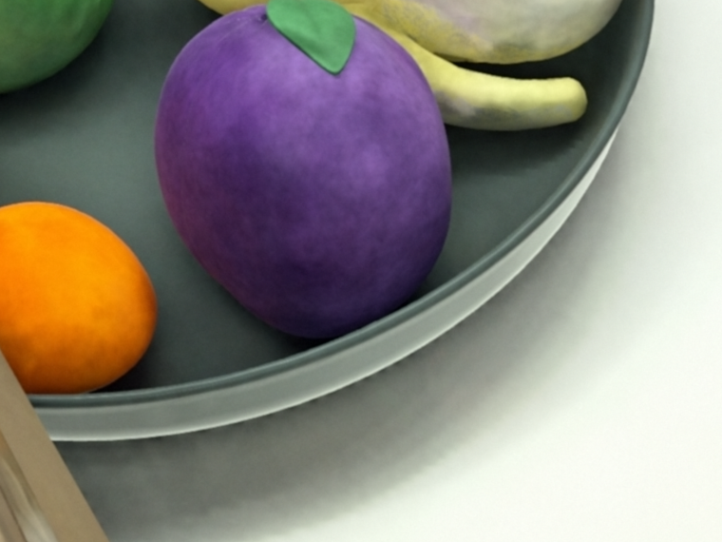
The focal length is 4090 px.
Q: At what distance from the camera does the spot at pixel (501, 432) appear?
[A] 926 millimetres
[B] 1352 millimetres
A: [A]
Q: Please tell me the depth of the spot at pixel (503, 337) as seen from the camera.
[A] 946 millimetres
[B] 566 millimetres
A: [A]
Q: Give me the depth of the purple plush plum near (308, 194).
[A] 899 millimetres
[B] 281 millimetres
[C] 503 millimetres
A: [A]
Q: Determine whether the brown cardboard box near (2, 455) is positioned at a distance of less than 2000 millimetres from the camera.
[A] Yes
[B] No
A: [A]
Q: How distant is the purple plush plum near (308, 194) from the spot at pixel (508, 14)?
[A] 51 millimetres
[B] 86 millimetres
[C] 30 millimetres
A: [B]
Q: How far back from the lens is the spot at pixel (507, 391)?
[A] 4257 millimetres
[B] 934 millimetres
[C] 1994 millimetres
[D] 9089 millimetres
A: [B]
